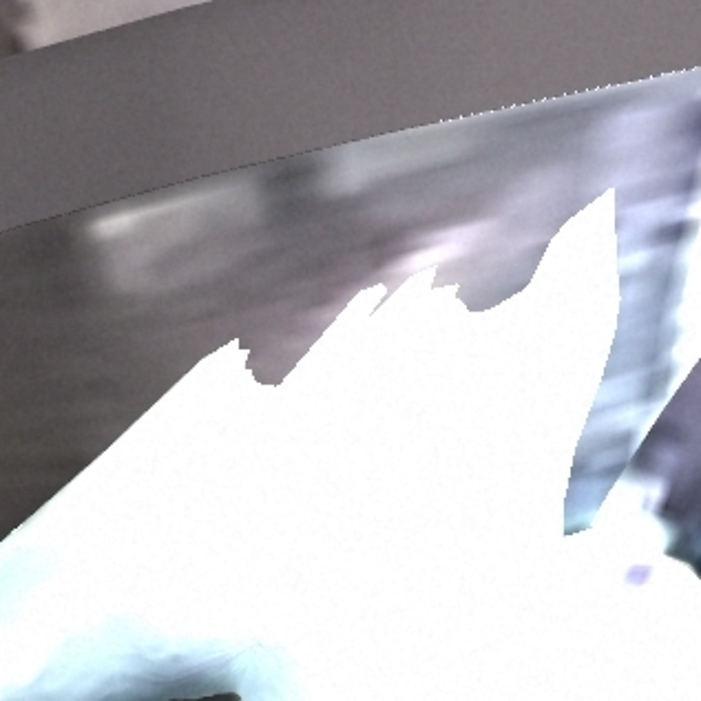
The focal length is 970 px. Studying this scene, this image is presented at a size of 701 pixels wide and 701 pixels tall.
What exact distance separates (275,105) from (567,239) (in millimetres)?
26

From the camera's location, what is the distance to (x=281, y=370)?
79 mm

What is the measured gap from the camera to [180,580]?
8.8 cm

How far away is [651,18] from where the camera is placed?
0.221ft

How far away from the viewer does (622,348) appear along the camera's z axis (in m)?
0.09

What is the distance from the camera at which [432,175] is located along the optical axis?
0.07 meters

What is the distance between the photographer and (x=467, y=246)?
2.98 inches

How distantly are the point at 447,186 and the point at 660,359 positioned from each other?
30mm

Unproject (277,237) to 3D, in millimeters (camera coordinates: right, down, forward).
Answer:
(-5, -8, 71)

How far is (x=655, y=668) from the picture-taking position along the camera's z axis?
0.13 meters

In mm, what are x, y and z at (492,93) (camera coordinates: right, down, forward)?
(9, -17, 68)

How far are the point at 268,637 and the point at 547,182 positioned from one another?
49 mm

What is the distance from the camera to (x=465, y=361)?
0.270ft

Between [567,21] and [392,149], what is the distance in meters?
0.01

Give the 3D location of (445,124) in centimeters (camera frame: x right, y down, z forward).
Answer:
(0.6, -1.5, 6.8)

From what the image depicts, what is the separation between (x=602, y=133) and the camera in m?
0.07
